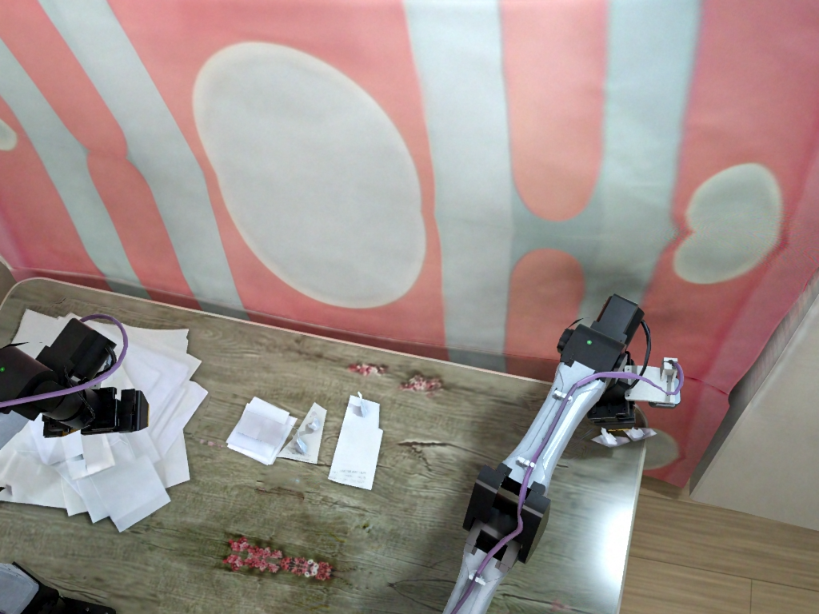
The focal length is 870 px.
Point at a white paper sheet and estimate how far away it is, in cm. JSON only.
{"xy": [351, 465], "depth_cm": 145.0}
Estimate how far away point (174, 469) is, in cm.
148.7
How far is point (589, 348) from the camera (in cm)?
113.1
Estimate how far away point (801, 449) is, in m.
1.645
